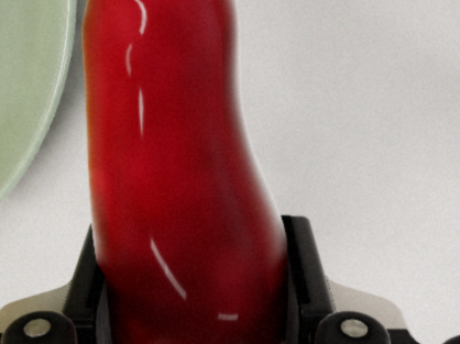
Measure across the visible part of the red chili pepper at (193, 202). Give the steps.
Actual size ≈ 3.6 cm
Endpoints: (90, 204), (274, 201)
Size in pixels = √((274 − 90)² + (204 − 201)²) = 184 px
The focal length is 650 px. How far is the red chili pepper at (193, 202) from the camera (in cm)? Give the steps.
Depth = focal length × actual size / size in pixels = 650 × 3.6 / 184 = 12.7 cm
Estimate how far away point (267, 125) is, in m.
0.210
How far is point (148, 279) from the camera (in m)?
0.118
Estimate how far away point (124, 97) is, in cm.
11.4
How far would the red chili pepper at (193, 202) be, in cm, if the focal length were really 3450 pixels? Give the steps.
Depth = focal length × actual size / size in pixels = 3450 × 3.6 / 184 = 67.5 cm
